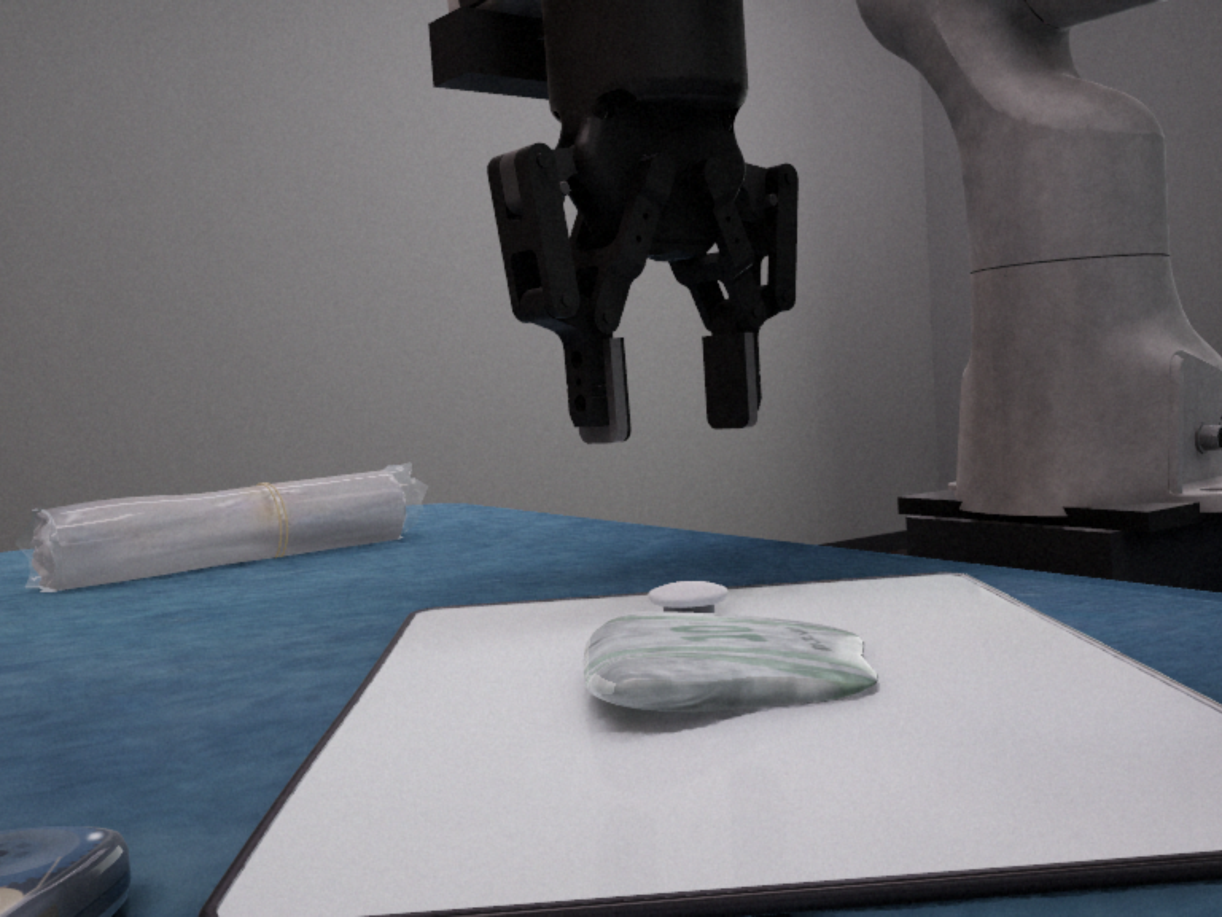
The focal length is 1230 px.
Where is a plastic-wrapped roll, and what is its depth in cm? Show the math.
Location: (334, 519)
Edge pixels: (22, 552), (421, 504)
Size in the image = sqrt((421 - 22)^2 + (552 - 504)^2) = 402 px
Real size ≈ 23.0 cm
Distance = focal length * real size / size in the image = 1230 * 23.0 / 402 = 70.4 cm
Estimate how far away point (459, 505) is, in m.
0.990
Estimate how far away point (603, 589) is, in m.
0.552
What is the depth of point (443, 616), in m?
0.490
